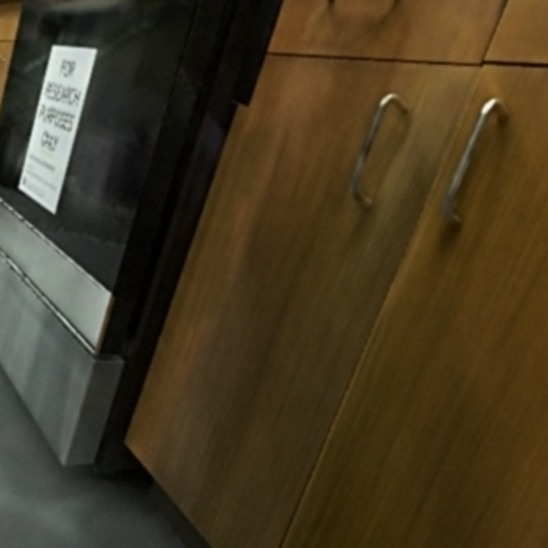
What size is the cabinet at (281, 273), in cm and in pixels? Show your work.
Actual span ≈ 59.3 cm
Endpoints: (182, 510), (371, 60)
Apparent span = √((371 − 182)² + (510 − 60)²) = 488 px
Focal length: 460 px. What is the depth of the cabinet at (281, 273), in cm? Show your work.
Depth = focal length × actual span ÷ apparent span = 460 × 59.3 ÷ 488 = 55.9 cm
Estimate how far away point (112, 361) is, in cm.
67.7
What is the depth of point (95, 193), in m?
0.69
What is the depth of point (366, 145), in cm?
43.2
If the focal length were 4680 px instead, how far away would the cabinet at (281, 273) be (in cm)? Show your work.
Depth = focal length × actual span ÷ apparent span = 4680 × 59.3 ÷ 488 = 568.7 cm
